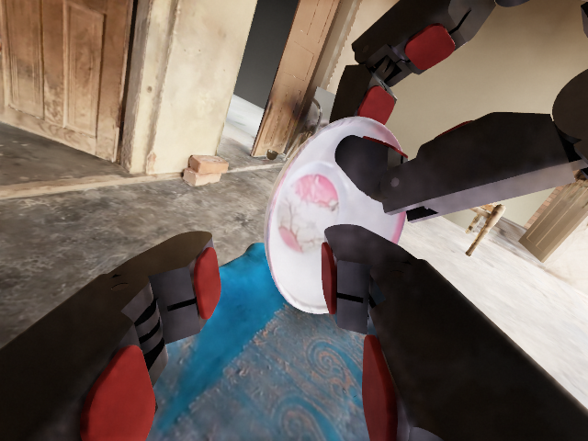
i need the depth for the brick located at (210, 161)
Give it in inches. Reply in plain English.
The depth of the brick located at (210, 161) is 70.1 inches.

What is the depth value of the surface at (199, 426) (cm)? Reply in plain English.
The z-distance from the camera to the surface at (199, 426) is 25.9 centimetres.

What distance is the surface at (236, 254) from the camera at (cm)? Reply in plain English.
The surface at (236, 254) is at a depth of 130.7 centimetres.

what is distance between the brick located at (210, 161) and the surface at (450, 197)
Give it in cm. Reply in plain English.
The distance separating the brick located at (210, 161) and the surface at (450, 197) is roughly 176.9 centimetres.

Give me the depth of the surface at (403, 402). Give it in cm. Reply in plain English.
From the viewpoint of this photo, the surface at (403, 402) is 6.5 centimetres away.

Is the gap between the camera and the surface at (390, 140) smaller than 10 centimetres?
No

